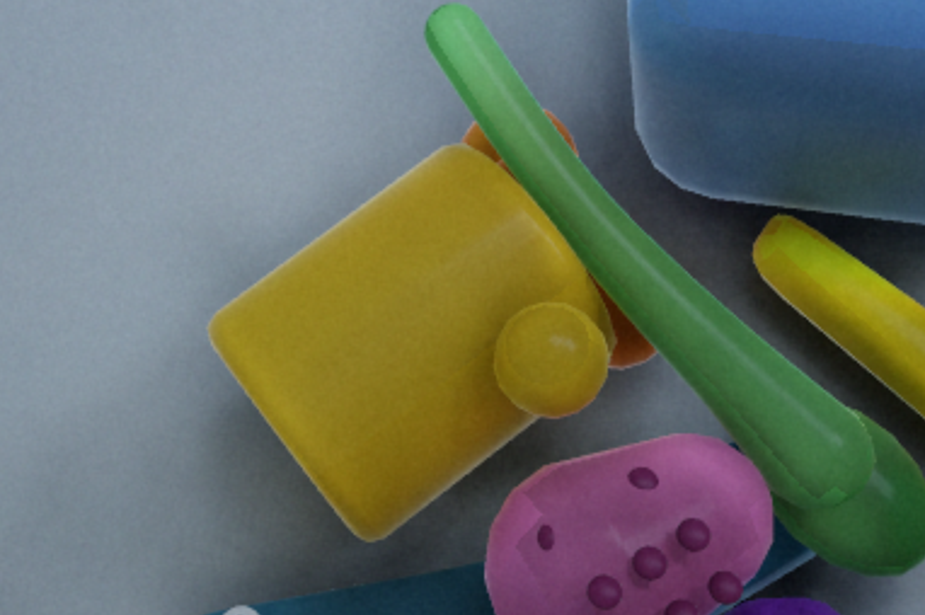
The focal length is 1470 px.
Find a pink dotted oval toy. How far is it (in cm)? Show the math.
Location: (688, 524)
Edge pixels: (489, 593), (772, 523)
Size in the image = √((772 - 489)² + (593 - 523)²) = 292 px
True size ≈ 3.9 cm
Depth = focal length · true size / size in the image = 1470 · 3.9 / 292 = 19.6 cm
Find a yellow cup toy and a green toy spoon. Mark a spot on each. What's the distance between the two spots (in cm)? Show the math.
Yellow cup toy: pixel (424, 269), depth ≈ 20.4 cm
Green toy spoon: pixel (812, 453), depth ≈ 19.7 cm
Gap across the image ≈ 5.8 cm
Depth gap = 20.4 - 19.7 = 0.7 cm
Total distance = √(gap across the image² + depth gap²) = √(5.8² + 0.7²) = 5.8 cm
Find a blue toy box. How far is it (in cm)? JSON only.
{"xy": [899, 27], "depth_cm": 19.5}
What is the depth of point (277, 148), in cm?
26.6
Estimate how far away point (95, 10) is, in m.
0.285
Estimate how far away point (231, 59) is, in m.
0.276
